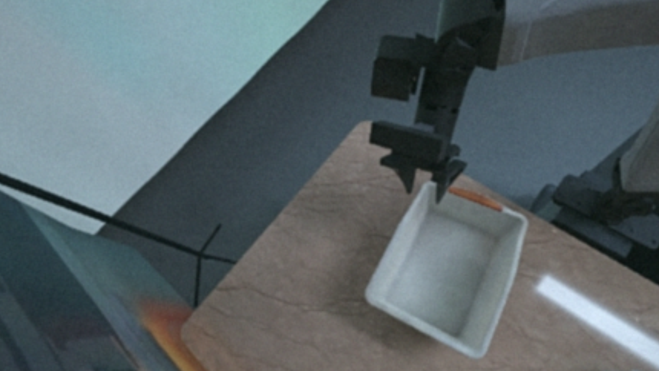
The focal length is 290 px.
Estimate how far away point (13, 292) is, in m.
0.405
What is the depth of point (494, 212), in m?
0.555
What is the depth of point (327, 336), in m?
0.602
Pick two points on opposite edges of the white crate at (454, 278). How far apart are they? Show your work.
Real size ≈ 20.1 cm
Edge pixels: (394, 235), (508, 292)
Size in the image = √((508 - 394)² + (292 - 235)²) = 127 px
